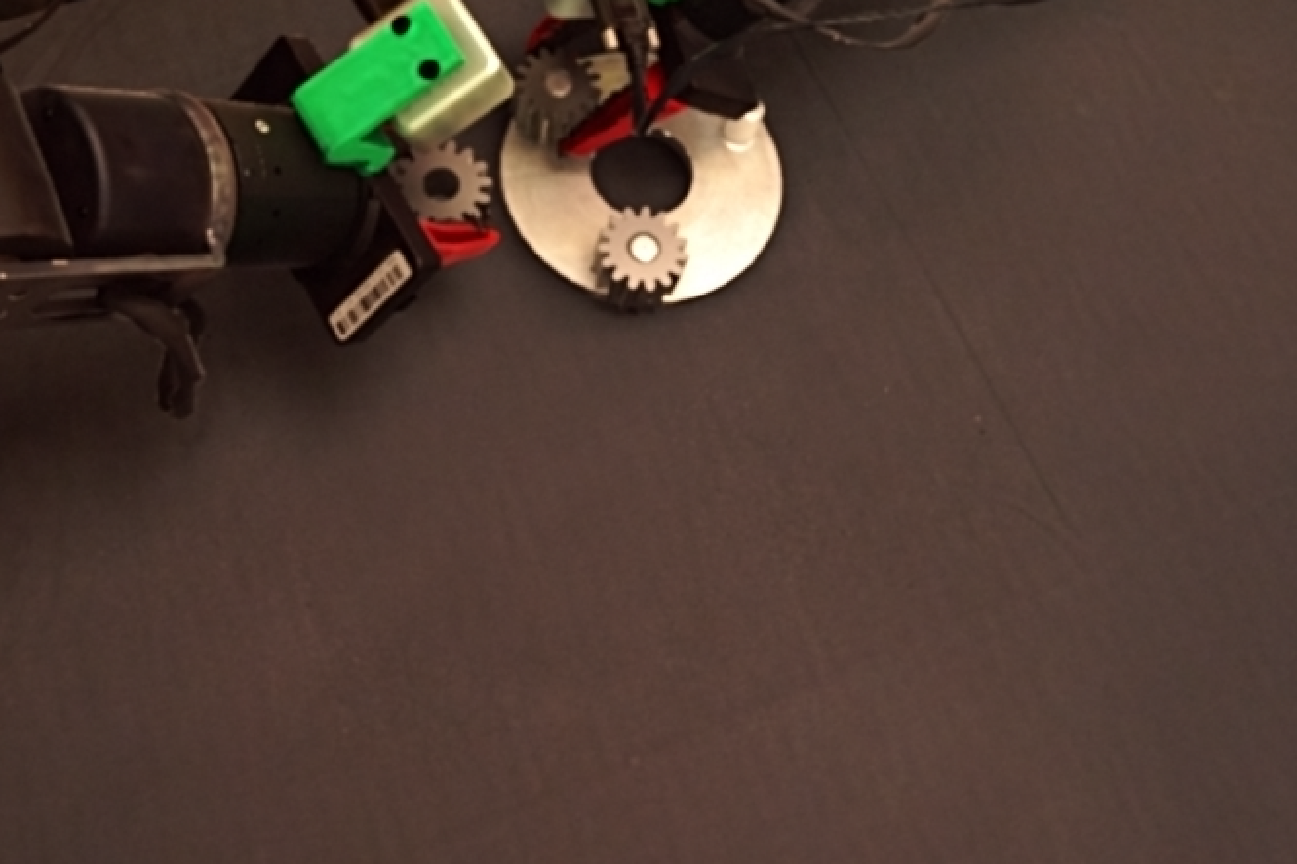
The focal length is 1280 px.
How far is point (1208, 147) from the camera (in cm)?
65.7
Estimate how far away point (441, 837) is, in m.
0.51
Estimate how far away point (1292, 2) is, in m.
0.69
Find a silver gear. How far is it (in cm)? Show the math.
Pixel: (609, 256)
Endpoints: (619, 296), (662, 210)
Size in the image = √((662 − 619)² + (296 − 210)²) = 96 px
True size ≈ 4.4 cm
Distance = focal length × true size / size in the image = 1280 × 4.4 / 96 = 58.7 cm
